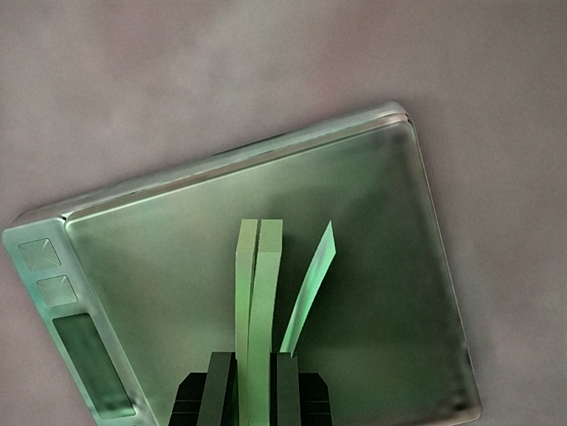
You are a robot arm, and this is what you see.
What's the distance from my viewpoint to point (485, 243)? 20 centimetres
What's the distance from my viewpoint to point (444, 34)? 17 centimetres
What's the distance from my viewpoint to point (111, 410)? 21 centimetres
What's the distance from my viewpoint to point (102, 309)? 18 centimetres
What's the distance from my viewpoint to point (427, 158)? 18 centimetres
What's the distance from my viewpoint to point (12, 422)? 22 centimetres
